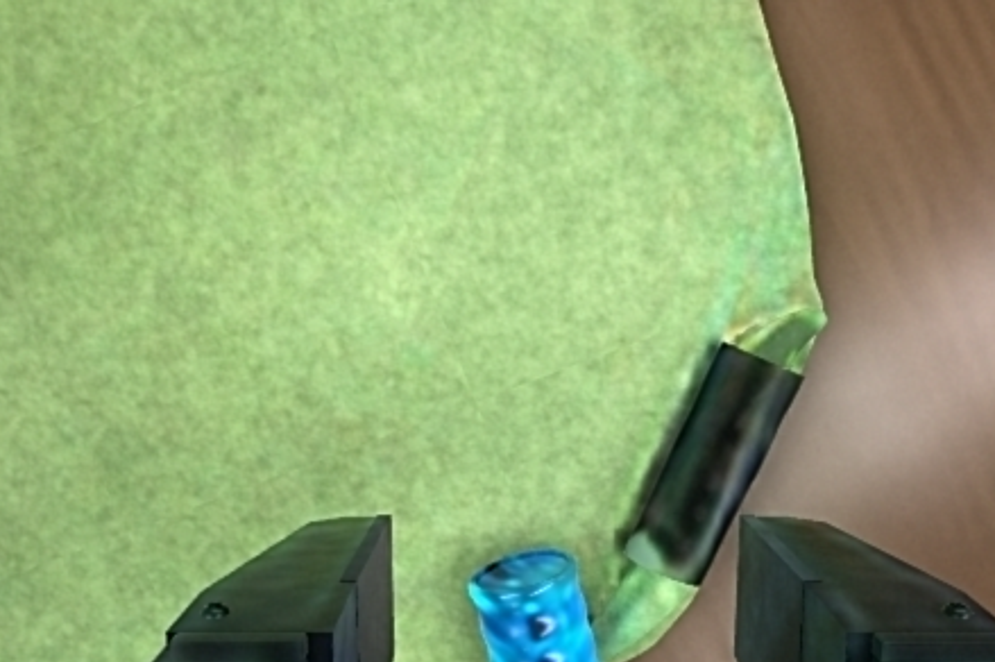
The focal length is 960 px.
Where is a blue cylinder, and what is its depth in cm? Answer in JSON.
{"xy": [551, 606], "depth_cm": 18.4}
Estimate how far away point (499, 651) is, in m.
0.19
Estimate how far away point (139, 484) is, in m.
0.20
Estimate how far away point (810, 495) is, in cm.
20.5
